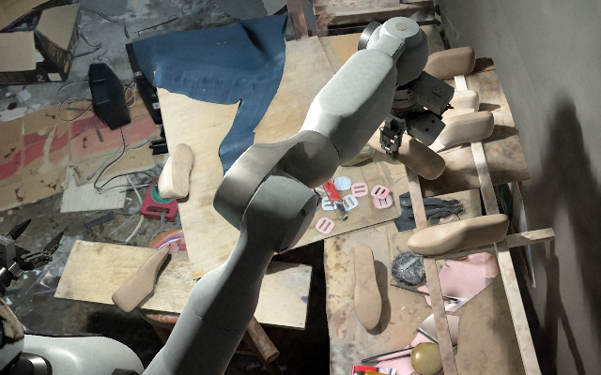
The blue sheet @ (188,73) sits six feet from the camera.
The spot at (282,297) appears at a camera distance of five feet.
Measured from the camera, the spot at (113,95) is eight feet away.
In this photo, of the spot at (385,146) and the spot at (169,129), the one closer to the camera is the spot at (385,146).
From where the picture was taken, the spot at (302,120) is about six feet away.
